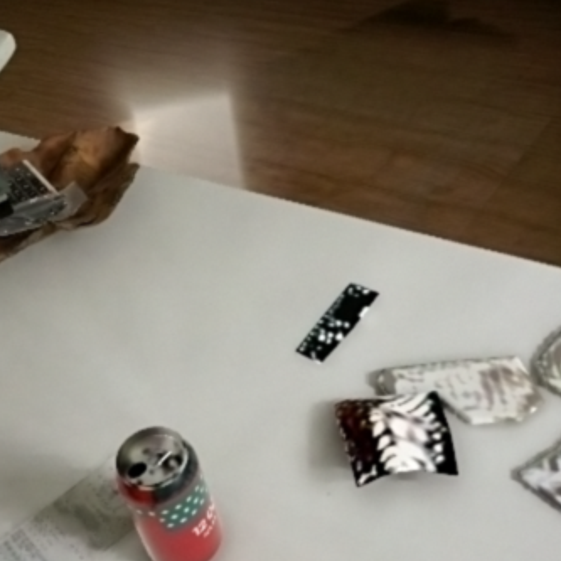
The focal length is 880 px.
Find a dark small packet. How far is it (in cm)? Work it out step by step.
Position in the image: (425, 428)
Edge pixels: (343, 443), (449, 430)
Apparent size = √((449 - 343)² + (443 - 430)²) = 107 px
Real size ≈ 8.9 cm
Distance from the camera = focal length × real size / apparent size = 880 × 8.9 / 107 = 73.2 cm
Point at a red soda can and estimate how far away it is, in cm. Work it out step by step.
Position in the image: (177, 518)
Edge pixels: (131, 517), (206, 481)
Apparent size = √((206 - 131)² + (517 - 481)²) = 83 px
Real size ≈ 6.4 cm
Distance from the camera = focal length × real size / apparent size = 880 × 6.4 / 83 = 67.9 cm
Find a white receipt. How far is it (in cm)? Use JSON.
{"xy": [74, 514], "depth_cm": 78.3}
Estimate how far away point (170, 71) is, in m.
2.85
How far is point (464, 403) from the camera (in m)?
0.77
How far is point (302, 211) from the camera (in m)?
1.02
